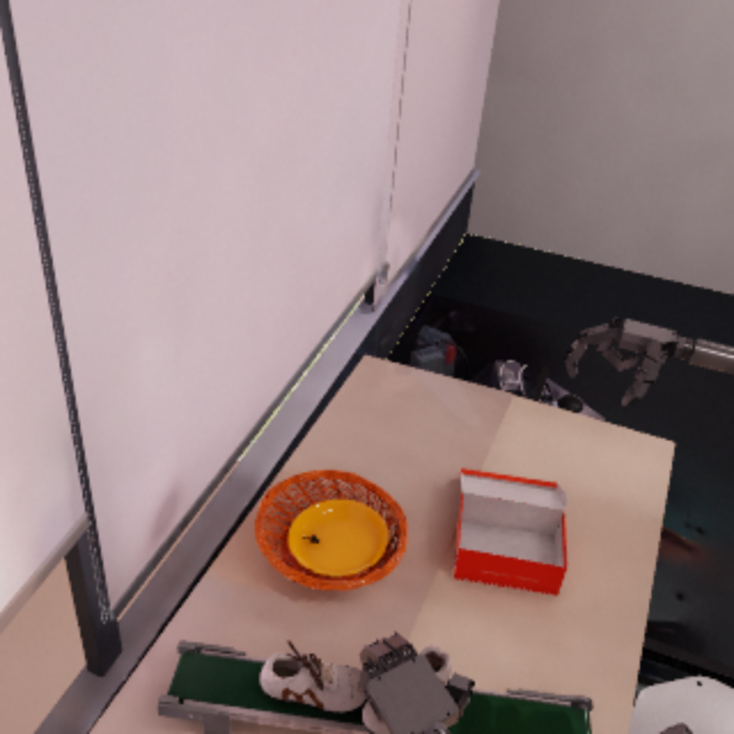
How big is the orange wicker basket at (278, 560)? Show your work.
Real size ≈ 29.7 cm
Edges: (254, 529), (408, 529)
Apparent size = 408 − 254 = 154 px
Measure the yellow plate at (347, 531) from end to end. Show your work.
Real size ≈ 20.4 cm
Edges: (286, 537), (389, 537)
Apparent size = 389 − 286 = 103 px
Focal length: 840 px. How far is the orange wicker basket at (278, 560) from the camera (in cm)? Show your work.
Distance from the camera = focal length × real size ÷ apparent size = 840 × 29.7 ÷ 154 = 162.0 cm
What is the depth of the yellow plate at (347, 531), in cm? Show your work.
Distance from the camera = focal length × real size ÷ apparent size = 840 × 20.4 ÷ 103 = 166.4 cm
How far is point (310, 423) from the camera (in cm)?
270.7
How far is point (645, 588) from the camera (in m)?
1.66
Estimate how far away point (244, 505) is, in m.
2.26
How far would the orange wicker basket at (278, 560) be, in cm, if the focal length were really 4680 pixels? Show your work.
Distance from the camera = focal length × real size ÷ apparent size = 4680 × 29.7 ÷ 154 = 902.6 cm
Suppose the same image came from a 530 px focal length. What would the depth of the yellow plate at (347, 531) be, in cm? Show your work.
Distance from the camera = focal length × real size ÷ apparent size = 530 × 20.4 ÷ 103 = 105.0 cm
